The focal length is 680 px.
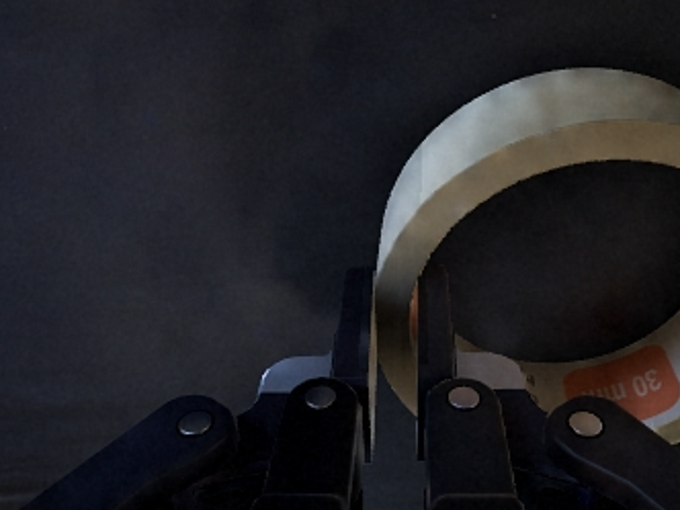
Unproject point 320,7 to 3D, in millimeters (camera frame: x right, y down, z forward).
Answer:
(-4, -53, 143)

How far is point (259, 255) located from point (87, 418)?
83mm

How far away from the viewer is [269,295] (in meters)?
0.186

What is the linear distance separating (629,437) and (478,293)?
0.277ft

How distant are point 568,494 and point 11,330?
16.0cm

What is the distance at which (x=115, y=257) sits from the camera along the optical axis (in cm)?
18.3

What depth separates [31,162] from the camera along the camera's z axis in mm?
170

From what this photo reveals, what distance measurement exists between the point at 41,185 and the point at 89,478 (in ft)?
0.315

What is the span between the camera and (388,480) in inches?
8.73

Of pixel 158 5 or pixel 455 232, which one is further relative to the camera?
pixel 455 232

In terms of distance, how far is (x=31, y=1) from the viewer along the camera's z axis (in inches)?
5.86

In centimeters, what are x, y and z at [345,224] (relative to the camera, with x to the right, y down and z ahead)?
(0.2, -0.8, 17.1)

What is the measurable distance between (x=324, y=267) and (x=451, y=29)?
0.069m

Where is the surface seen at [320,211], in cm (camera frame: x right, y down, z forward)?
(-0.4, -1.1, 17.0)

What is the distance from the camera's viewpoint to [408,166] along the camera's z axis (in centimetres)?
15.6

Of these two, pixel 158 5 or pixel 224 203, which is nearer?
pixel 158 5

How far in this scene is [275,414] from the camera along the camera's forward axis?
0.376 feet

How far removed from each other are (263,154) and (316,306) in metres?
0.046

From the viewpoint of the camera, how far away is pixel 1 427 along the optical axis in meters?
0.221

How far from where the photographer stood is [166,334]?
7.71 inches
